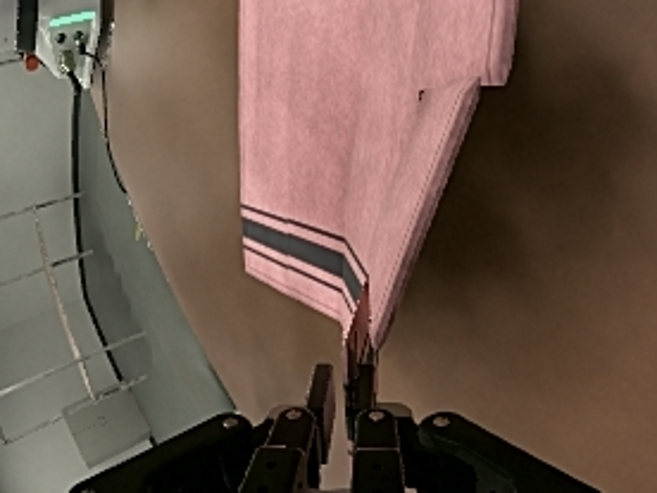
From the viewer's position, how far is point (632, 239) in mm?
148

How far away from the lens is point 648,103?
130 millimetres

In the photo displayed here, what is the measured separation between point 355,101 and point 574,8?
5.29 inches

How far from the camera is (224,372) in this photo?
0.517 m

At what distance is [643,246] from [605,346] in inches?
2.07

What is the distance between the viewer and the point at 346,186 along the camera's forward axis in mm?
266

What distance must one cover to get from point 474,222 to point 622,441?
0.141m

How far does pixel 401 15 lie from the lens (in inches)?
6.94

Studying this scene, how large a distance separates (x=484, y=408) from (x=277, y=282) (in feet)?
0.645

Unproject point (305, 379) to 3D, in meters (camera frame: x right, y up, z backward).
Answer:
(-0.022, -0.120, -0.370)

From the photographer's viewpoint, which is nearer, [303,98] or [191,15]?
[303,98]

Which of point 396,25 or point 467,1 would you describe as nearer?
point 467,1

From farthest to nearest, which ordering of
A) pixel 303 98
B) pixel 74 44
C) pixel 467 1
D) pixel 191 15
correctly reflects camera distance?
pixel 74 44 > pixel 191 15 > pixel 303 98 > pixel 467 1

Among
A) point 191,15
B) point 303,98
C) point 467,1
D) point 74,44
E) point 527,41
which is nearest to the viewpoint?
point 467,1

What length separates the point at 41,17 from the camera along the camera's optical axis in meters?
0.512

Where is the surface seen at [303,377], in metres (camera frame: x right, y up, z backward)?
(-0.024, -0.118, -0.372)

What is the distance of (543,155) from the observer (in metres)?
0.172

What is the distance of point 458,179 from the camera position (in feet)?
0.690

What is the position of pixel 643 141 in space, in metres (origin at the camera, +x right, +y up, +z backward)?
(0.125, 0.048, -0.136)

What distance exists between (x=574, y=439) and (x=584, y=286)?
0.088m

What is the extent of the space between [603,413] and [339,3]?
0.277 m

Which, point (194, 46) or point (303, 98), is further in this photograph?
point (194, 46)

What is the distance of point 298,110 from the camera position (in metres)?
0.283
